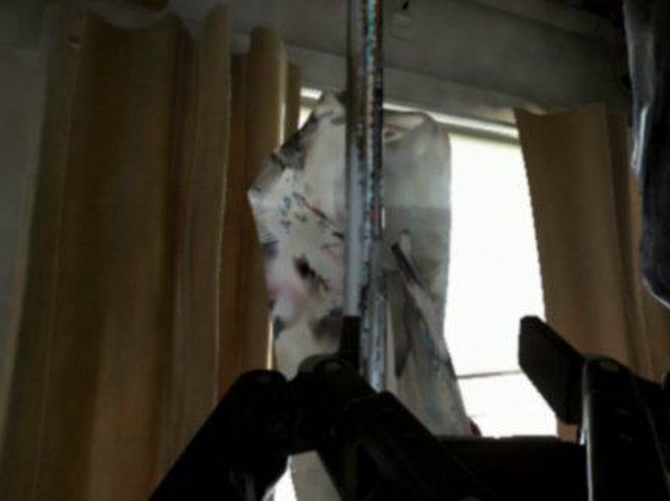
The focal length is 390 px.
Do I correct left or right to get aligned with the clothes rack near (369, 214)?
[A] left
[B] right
[A]
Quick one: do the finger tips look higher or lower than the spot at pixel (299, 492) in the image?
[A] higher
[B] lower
[A]
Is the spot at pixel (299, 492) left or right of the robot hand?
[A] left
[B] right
[A]
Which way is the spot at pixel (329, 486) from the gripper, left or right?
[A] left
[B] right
[A]
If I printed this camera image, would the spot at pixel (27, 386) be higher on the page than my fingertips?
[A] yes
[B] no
[B]
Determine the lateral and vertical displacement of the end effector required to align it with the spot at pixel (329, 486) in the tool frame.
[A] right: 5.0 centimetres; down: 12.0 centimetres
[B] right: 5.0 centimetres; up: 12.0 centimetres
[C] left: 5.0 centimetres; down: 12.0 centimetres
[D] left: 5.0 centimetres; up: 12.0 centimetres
[C]
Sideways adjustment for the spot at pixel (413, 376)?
left: 0.6 centimetres
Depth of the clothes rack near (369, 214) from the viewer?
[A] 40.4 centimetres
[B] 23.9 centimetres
[B]
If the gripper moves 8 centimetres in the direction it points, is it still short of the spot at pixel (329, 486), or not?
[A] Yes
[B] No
[B]
